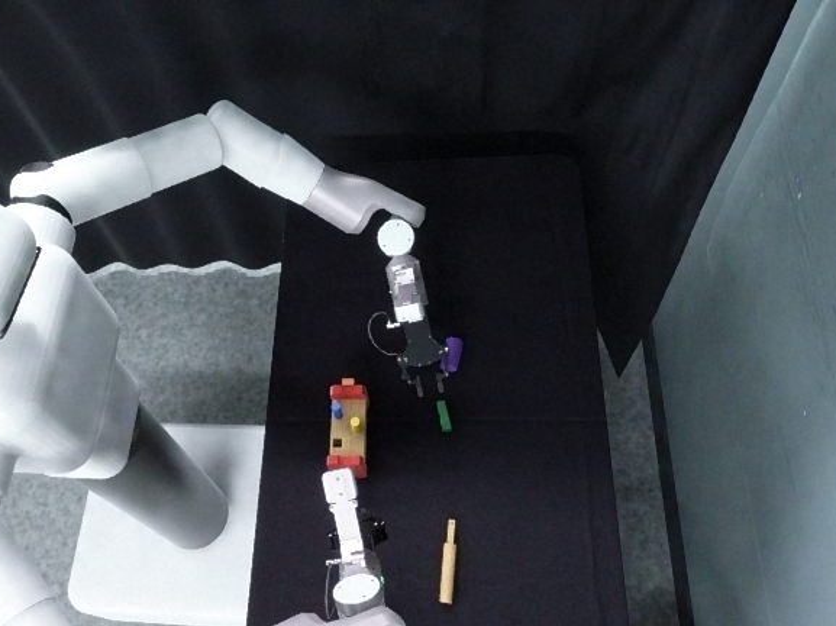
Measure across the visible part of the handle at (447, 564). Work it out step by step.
True span ~ 12.9 cm
Edge pixels: (445, 602), (451, 520)
Span in pixels = sqrt((451 - 445)**2 + (602 - 520)**2) = 82 px
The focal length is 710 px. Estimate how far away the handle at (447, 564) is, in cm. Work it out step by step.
Distance from the camera = focal length * true span / span in pixels = 710 * 12.9 / 82 = 111.7 cm
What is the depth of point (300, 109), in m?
1.70
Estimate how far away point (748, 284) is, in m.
1.34
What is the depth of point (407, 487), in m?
1.22
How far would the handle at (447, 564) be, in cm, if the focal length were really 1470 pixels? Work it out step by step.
Distance from the camera = focal length * true span / span in pixels = 1470 * 12.9 / 82 = 231.3 cm
